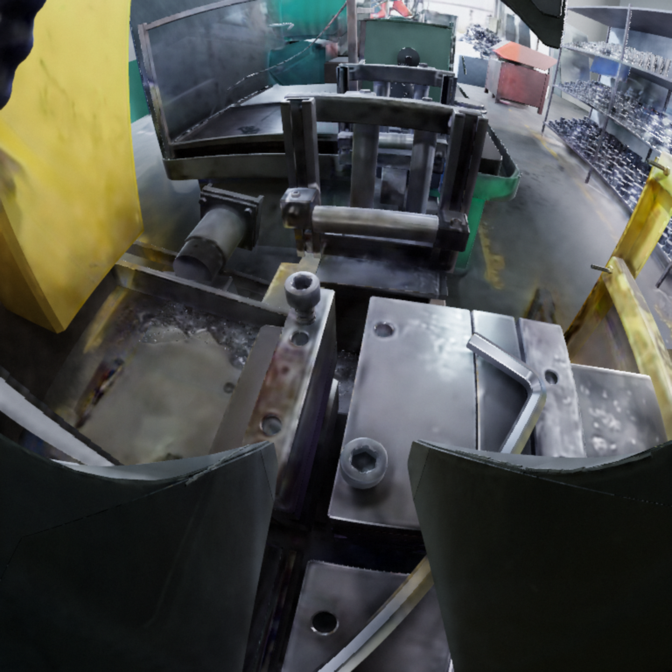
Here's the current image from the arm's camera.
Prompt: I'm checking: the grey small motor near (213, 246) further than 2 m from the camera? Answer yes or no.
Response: No.

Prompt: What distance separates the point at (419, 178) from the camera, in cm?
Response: Approximately 42.1 cm.

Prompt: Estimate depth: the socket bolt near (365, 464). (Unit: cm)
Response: Approximately 11.0 cm.

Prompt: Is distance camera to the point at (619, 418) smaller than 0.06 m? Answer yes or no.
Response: No.

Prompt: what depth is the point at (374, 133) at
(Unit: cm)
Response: Approximately 38.8 cm.

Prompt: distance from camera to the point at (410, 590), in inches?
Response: Approximately 3.3 in.

